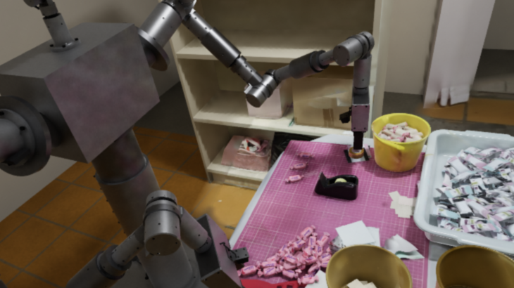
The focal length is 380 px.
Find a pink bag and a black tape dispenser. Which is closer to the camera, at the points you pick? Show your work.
Pink bag: at (253, 148), depth ≈ 213.0 cm
Black tape dispenser: at (336, 183), depth ≈ 103.7 cm
Compare the depths: 103.7 < 213.0
Closer: black tape dispenser
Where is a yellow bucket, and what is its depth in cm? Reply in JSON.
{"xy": [402, 154], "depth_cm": 105.0}
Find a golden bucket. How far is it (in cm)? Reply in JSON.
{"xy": [469, 273], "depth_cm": 78.5}
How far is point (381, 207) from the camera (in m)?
1.014
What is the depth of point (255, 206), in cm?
108.6
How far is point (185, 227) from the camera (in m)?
0.654
